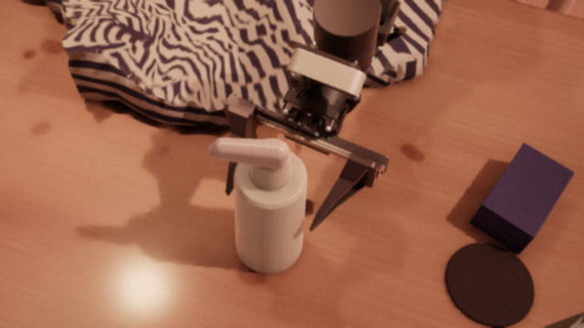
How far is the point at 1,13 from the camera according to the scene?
0.801 m

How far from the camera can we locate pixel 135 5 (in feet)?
2.541

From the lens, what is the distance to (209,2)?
0.816 m

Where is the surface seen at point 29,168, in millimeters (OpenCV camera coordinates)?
(-300, 5, 674)

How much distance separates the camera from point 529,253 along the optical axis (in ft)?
2.114

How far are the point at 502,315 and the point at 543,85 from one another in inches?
13.10

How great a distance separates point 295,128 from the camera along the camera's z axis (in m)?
0.583

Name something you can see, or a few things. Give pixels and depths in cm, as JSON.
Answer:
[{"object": "coaster", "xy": [474, 267], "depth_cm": 62.8}, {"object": "pale pump bottle", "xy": [260, 233], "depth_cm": 54.3}, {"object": "small dark blue box", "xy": [506, 221], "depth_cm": 61.5}]

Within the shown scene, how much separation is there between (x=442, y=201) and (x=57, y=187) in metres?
0.436

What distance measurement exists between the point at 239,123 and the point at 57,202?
240 mm

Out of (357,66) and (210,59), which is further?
(210,59)

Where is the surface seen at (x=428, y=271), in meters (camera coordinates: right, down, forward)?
(0.145, 0.114, 0.628)

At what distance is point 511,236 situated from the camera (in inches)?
24.69

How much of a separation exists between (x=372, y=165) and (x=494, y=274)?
202mm

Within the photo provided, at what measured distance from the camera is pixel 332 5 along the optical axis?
0.535 m

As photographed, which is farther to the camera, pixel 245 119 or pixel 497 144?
pixel 497 144

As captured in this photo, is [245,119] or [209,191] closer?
[245,119]

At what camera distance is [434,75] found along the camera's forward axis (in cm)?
77.6
